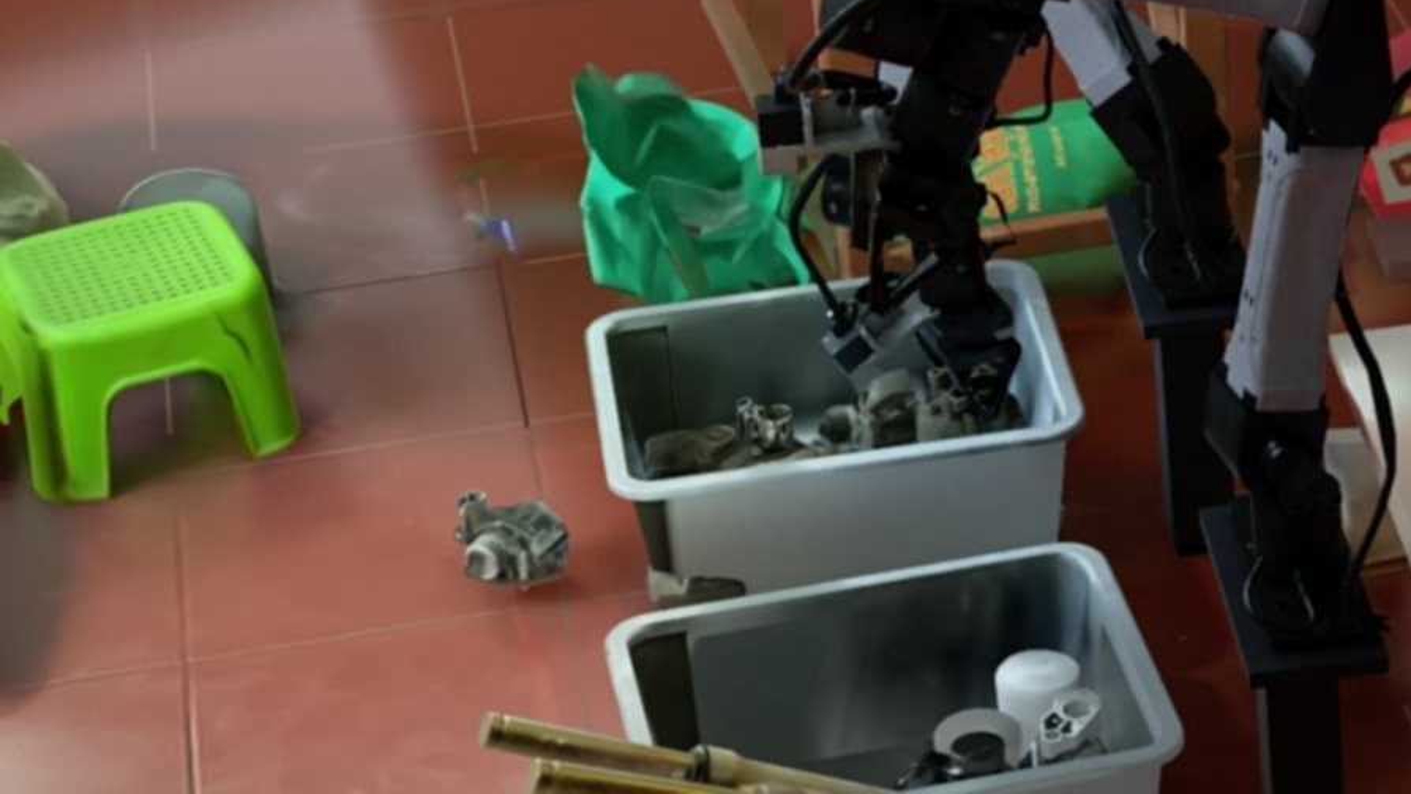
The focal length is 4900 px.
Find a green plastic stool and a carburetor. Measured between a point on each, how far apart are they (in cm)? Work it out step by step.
Green plastic stool: at (164, 299), depth ≈ 411.6 cm
Carburetor: at (501, 537), depth ≈ 389.4 cm
Difference in the image plane ≈ 35.4 cm
Depth difference = 411.6 - 389.4 = 22.2 cm
Distance = √(difference in the image plane² + depth difference²) = √(35.4² + 22.2²) = 41.8 cm
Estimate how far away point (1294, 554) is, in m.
3.33
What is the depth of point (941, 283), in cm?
394.5
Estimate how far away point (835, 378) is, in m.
4.10
